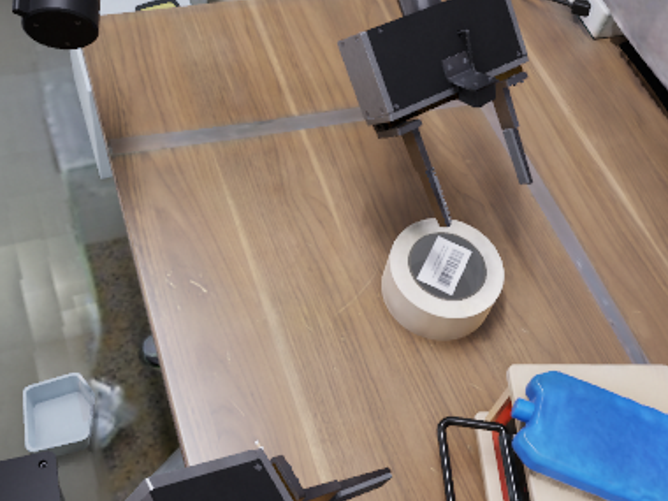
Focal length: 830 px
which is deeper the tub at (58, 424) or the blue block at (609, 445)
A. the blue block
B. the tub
B. the tub
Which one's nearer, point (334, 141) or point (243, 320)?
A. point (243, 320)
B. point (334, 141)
A. point (243, 320)
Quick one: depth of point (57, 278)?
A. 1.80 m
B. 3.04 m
A. 1.80 m
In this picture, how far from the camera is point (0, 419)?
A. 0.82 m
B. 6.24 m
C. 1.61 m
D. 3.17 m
C. 1.61 m
